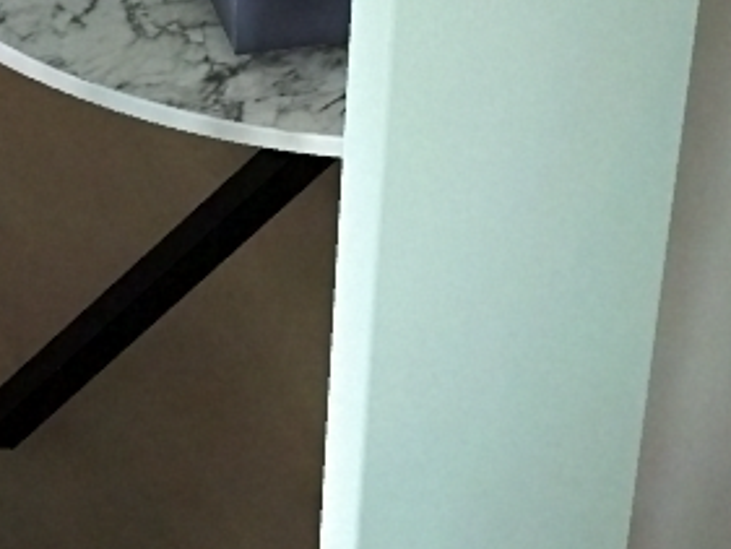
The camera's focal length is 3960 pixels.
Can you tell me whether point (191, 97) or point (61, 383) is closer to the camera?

point (191, 97)

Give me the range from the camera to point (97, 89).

2.96 m

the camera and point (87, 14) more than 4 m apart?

no

